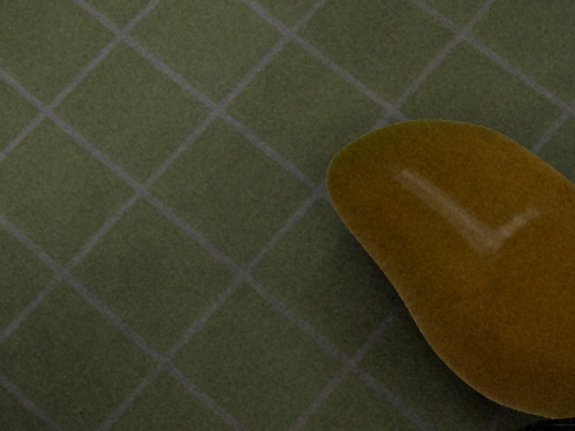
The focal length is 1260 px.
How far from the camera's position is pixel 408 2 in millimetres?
453

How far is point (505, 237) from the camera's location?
35.9 cm

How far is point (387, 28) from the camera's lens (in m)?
0.450

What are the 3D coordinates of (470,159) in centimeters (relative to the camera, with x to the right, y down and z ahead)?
(5.5, -1.7, 37.8)

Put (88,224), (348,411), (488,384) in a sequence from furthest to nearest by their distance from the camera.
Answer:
(88,224), (348,411), (488,384)

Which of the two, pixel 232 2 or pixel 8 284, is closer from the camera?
pixel 8 284

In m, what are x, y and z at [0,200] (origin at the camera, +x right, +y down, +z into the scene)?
(-0.100, -0.005, 0.439)

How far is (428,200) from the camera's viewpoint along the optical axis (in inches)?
14.69

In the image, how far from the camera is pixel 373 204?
0.383 metres

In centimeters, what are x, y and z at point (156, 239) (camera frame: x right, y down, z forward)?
(-4.5, 0.8, 42.9)

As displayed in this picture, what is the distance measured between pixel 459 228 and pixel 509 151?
34 mm

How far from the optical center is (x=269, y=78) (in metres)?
0.447

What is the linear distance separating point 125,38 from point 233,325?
0.116 m

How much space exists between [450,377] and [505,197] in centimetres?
7.1

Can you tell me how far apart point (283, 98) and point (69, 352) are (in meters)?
0.115

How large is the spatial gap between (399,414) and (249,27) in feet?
0.491

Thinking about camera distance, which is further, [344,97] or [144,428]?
[344,97]

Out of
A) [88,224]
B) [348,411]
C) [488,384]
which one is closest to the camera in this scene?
[488,384]

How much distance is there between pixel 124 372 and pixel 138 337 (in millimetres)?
12

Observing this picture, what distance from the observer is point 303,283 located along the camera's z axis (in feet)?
1.379

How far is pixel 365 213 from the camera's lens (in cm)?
38.6

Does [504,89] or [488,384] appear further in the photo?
[504,89]

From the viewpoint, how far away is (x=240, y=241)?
0.427m
